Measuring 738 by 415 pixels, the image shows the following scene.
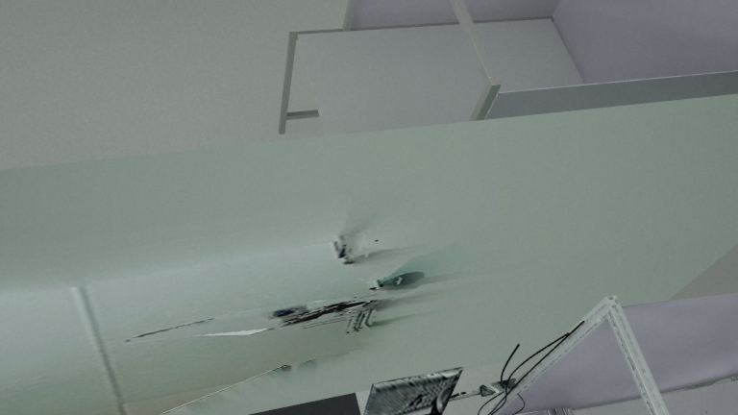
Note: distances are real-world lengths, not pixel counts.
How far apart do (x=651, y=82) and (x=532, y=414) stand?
3.889ft

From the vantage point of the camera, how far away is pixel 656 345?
2.076 meters

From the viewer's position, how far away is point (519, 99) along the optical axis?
2106 millimetres

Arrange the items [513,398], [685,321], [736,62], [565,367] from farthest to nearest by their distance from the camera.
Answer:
[736,62] → [513,398] → [565,367] → [685,321]

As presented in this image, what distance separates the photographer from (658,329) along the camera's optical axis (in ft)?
6.379

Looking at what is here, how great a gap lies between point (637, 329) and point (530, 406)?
2.227ft

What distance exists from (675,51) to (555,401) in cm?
148.4

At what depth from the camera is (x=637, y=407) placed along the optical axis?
2621mm

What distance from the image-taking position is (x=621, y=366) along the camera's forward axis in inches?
86.98

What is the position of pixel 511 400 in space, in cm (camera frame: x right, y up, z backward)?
(44.7, -60.4, -226.7)

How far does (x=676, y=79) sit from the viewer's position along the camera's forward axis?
7.321ft

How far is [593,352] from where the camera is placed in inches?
79.16

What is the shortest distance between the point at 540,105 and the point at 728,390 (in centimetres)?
142.0

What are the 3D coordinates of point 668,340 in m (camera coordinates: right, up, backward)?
(0.851, -0.378, -2.055)

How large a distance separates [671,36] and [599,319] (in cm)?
166.7

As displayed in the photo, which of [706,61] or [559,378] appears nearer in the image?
[559,378]

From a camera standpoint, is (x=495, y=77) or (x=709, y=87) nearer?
(x=495, y=77)

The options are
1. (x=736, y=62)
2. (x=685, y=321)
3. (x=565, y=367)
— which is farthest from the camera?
(x=736, y=62)

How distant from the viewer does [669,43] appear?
2927mm

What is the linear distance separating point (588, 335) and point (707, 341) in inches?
21.12

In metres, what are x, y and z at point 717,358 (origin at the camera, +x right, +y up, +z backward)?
(1.163, -0.505, -2.414)

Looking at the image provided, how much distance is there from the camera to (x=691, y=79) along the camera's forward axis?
225.5cm

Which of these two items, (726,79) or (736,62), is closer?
(726,79)
